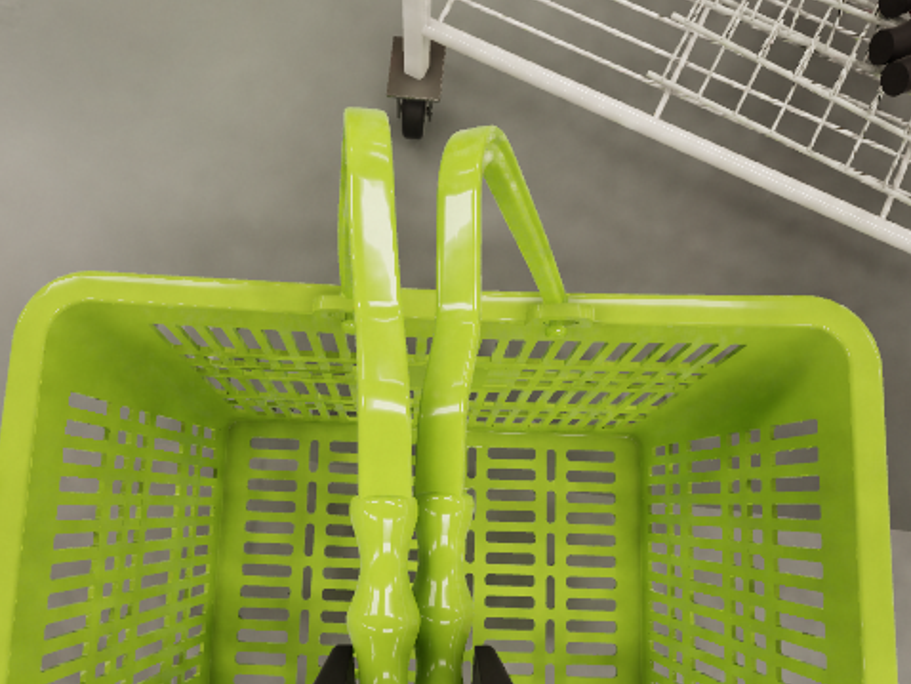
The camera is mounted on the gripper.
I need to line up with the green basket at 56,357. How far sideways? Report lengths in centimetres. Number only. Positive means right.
-14.8
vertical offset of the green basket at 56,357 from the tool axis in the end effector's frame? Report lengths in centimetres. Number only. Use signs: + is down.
1.8
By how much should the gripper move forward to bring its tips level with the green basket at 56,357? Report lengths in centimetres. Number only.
16.3
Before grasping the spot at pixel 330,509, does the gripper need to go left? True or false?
True
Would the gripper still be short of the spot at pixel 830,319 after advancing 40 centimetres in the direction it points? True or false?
False
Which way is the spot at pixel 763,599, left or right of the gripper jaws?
right
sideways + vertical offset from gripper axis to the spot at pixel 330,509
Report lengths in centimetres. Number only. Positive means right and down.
(-6.7, 22.9)
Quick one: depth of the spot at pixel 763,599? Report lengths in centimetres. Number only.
30.1
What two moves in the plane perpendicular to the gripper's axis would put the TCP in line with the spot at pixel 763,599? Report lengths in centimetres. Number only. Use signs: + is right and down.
(16.3, 13.1)
